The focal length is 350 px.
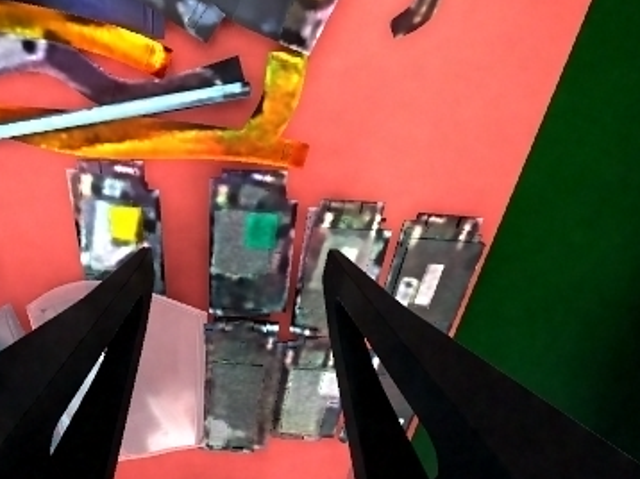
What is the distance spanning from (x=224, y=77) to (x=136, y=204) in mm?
80

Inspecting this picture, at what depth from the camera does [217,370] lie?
23.5cm

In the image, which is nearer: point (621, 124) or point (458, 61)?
point (458, 61)

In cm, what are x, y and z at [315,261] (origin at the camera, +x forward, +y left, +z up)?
(20.7, 0.8, -1.0)

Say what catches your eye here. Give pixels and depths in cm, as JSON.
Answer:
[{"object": "small board", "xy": [244, 288], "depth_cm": 20.8}]

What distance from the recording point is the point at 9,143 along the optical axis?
134 mm

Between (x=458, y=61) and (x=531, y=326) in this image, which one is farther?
(x=531, y=326)

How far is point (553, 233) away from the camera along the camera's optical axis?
23.9cm

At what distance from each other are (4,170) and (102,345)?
0.145 metres

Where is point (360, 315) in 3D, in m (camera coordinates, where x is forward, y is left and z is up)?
(0.092, -0.006, -0.016)

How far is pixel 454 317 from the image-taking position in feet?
0.817

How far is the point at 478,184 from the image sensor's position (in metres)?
0.208

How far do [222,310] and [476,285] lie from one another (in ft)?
0.498

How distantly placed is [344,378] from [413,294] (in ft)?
0.444

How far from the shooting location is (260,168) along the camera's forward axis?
0.571 ft

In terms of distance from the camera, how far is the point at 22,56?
115 mm

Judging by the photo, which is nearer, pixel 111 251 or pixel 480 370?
pixel 480 370

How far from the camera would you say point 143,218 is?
0.558 feet
